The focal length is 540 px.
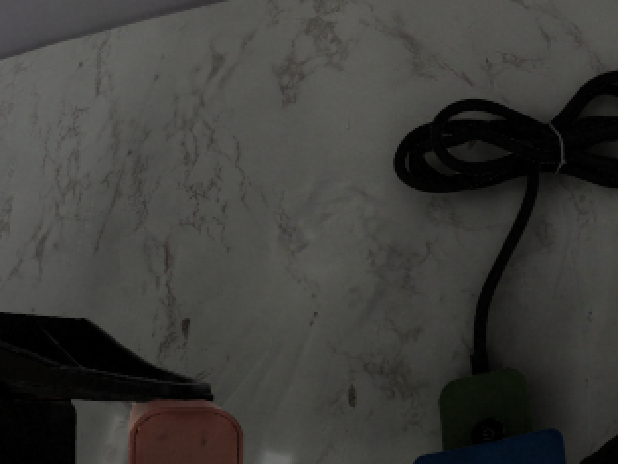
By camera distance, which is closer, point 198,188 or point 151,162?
point 198,188

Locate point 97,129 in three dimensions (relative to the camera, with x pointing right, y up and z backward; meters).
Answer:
(-0.205, 0.100, -0.492)

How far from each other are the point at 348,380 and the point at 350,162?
146mm

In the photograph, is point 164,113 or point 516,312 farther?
point 164,113

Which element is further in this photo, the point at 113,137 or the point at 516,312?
the point at 113,137

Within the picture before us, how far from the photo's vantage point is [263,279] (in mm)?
361

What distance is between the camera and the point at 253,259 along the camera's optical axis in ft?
1.213

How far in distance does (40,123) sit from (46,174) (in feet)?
0.274

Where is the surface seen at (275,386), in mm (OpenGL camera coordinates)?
(-18, -95, -327)

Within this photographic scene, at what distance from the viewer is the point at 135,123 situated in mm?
473

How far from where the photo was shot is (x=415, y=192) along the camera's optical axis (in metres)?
0.346

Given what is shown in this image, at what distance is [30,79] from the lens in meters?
0.588

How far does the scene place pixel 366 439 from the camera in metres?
0.295

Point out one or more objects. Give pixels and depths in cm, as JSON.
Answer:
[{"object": "black cord", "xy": [512, 243], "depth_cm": 28.3}]

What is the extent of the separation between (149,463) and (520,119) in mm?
272

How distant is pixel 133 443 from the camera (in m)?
0.117

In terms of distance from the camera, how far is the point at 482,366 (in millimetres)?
270

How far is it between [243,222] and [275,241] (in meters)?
0.032
